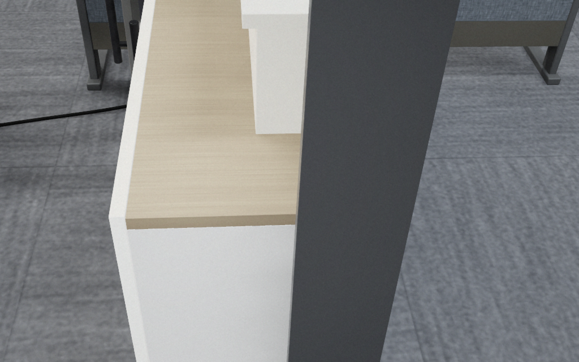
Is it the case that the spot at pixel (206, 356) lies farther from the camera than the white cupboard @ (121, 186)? Yes.
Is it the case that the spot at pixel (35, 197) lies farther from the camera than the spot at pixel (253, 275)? Yes.
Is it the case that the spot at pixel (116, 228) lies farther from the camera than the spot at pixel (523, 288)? No.
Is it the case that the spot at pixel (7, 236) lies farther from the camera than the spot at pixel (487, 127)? No.
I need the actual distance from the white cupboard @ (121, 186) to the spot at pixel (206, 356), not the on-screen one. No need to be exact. Approximately 20 centimeters.
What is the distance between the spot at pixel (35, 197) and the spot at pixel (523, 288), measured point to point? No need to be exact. About 85 centimeters.
